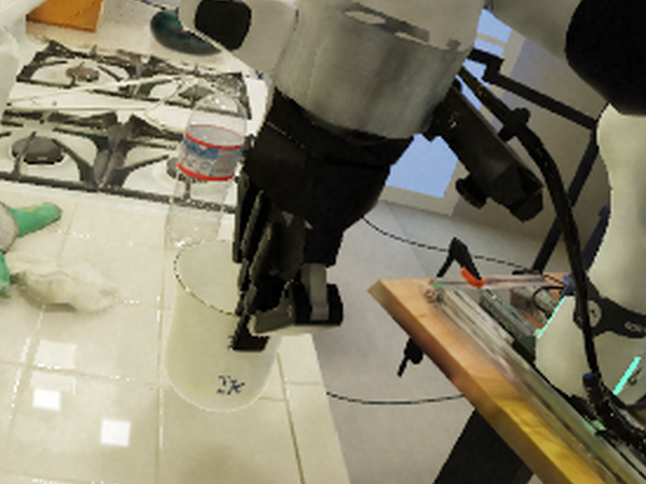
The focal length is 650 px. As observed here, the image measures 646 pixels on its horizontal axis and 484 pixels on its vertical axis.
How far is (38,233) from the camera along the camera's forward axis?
657 mm

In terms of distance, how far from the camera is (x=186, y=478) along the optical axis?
0.442 m

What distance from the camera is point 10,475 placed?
390mm

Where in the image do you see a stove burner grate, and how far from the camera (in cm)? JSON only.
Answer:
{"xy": [88, 170], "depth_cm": 79.0}

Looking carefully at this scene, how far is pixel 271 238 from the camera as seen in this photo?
13.11 inches

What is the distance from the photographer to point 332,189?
0.298 m

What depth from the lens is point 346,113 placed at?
267 millimetres

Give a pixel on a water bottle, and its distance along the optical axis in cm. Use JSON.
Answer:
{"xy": [196, 179], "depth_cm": 66.8}

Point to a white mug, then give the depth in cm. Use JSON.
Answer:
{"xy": [226, 374], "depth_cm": 41.7}

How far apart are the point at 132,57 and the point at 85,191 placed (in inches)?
24.78

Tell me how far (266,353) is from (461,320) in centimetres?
59.3

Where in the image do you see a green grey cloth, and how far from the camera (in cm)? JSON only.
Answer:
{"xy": [5, 222], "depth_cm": 62.0}

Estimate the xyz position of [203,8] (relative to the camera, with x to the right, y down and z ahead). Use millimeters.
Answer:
(-56, -108, 285)

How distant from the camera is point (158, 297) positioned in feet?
2.058

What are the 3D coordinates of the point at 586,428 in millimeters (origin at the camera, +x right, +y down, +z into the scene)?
(333, 235, 751)

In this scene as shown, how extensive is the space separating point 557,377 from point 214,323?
0.575 metres

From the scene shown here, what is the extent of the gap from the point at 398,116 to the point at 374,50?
3.3cm

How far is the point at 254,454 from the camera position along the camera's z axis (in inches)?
19.02
